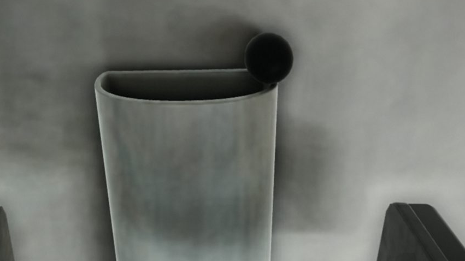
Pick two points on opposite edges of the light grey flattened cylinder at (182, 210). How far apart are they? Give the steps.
True span ≈ 2.6 cm
Endpoints: (111, 219), (272, 199)
Span in the image = √((272 - 111)² + (219 - 199)²) = 162 px
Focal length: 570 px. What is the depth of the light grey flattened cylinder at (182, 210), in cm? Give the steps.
Distance = focal length · true span / span in the image = 570 · 2.6 / 162 = 9.1 cm
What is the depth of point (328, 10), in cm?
8.6
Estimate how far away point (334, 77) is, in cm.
9.2
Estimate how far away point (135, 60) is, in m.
0.090
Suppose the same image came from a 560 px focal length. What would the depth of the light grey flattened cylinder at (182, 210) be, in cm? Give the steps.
Distance = focal length · true span / span in the image = 560 · 2.6 / 162 = 9.0 cm
